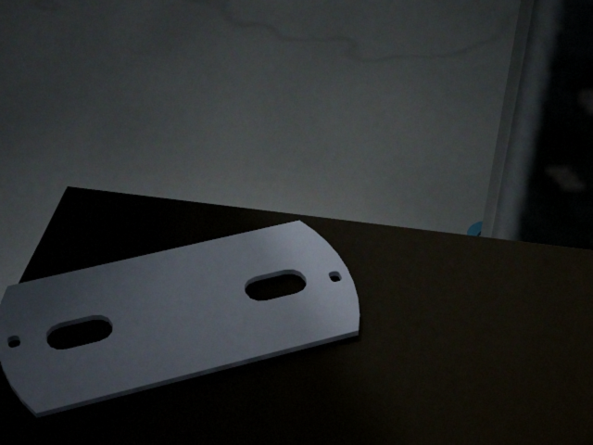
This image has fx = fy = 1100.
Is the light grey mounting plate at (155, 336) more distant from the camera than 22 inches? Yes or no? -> no
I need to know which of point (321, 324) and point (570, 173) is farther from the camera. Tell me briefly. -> That would be point (570, 173).
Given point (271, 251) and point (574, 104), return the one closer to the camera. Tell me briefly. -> Point (271, 251) is nearer.
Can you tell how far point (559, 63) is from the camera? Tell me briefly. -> Approximately 20.8 inches.
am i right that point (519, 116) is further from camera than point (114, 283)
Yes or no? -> yes
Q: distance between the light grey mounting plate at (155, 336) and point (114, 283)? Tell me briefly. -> Around 0.8 inches, point to point.
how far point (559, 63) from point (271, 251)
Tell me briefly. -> Around 11.3 inches, point to point.
